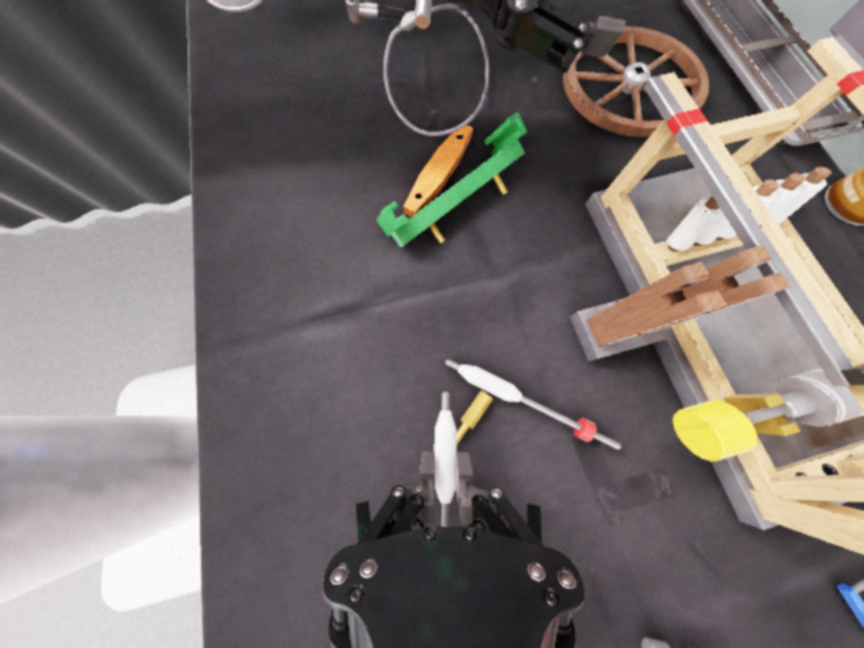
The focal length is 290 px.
tool-frame planar gripper move to the orange wooden bar @ 434,170 (centimeters; count left and down as positive): (+1, -19)
tool-frame planar gripper move to the wheel @ 633,74 (centimeters; count left and down as positive): (-19, -28)
tool-frame planar gripper move to the green wooden beam @ 504,150 (centimeters; count left and down as positive): (-5, -20)
the green wooden beam @ 504,150 depth along approach from the jaw tips (centimeters): 14
the wheel @ 633,74 approach depth from the gripper tips (centimeters): 19
axial distance tip to the orange wooden bar @ 434,170 (centimeters): 15
